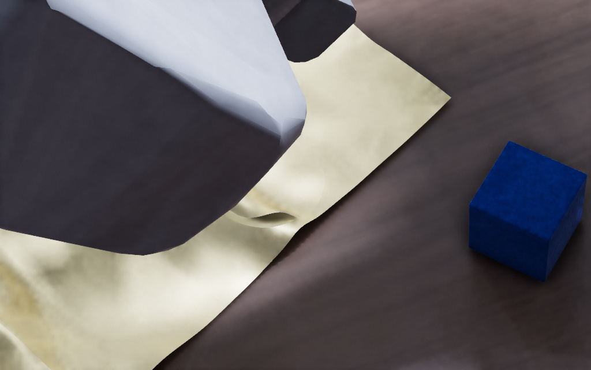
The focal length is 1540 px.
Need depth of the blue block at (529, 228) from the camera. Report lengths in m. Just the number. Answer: 0.428
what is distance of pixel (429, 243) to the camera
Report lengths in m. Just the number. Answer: 0.458
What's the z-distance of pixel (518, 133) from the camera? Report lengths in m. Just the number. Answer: 0.475
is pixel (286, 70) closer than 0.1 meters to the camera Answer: Nope.
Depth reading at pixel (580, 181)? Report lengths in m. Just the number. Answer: 0.435
